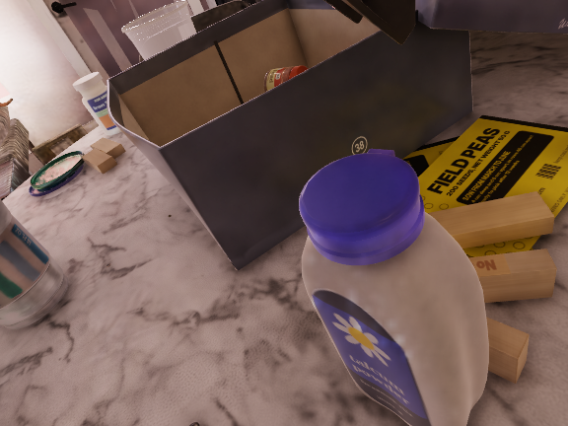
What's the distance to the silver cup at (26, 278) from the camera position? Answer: 33.5 cm
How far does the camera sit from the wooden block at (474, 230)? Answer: 23.8 cm
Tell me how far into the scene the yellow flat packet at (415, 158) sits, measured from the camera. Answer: 34.2 cm
